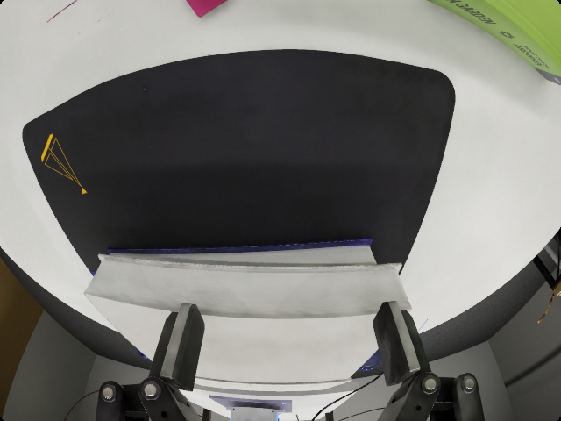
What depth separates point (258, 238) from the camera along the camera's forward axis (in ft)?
0.632

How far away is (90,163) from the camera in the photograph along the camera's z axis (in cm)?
14.9

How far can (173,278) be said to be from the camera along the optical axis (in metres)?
0.148

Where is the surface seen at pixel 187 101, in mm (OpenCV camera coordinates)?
(-57, -67, 128)

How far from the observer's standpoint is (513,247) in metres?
0.218

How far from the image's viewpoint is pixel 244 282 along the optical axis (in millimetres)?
149

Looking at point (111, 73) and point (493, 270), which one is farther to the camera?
point (493, 270)

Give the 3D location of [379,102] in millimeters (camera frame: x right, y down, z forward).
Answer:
(61, -67, 129)

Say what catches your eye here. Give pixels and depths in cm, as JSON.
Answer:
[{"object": "black mat", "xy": [325, 170], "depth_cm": 15.7}]

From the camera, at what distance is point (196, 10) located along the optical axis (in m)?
0.094

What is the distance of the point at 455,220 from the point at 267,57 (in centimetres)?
21.1

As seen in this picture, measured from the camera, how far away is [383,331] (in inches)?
3.69

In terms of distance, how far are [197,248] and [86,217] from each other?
12.3cm

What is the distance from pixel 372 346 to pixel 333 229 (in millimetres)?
104

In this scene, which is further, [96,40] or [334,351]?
[334,351]

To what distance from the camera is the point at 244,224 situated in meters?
0.184

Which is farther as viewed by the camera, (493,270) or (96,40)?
(493,270)

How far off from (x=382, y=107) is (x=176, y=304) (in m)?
0.177
